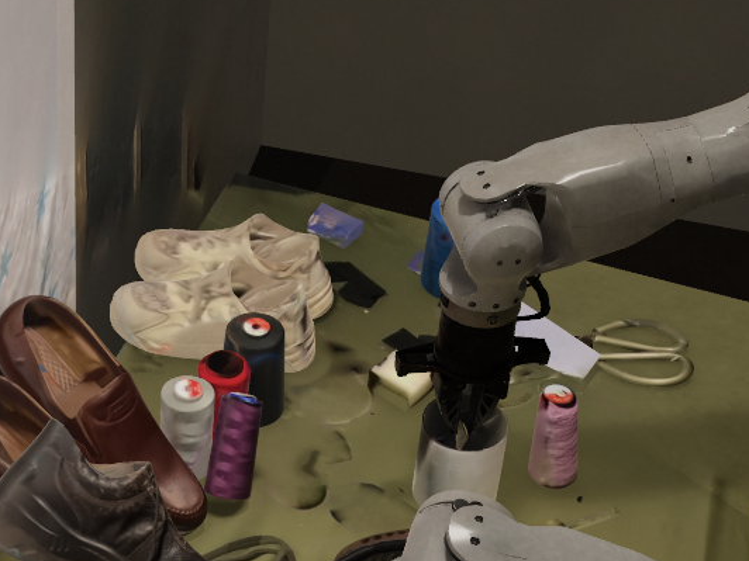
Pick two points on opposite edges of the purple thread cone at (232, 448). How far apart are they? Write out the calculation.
Physical size ≈ 10.5 cm
Endpoints: (226, 499), (240, 393)
Apparent size = √((240 - 226)² + (499 - 393)²) = 107 px
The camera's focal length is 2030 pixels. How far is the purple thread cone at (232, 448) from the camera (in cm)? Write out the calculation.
Depth = focal length · physical size / apparent size = 2030 · 10.5 / 107 = 199.2 cm
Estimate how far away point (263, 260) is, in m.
2.220
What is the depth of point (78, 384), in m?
2.030
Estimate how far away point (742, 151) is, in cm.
179.3
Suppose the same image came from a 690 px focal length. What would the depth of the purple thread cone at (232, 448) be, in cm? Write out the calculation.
Depth = focal length · physical size / apparent size = 690 · 10.5 / 107 = 67.7 cm
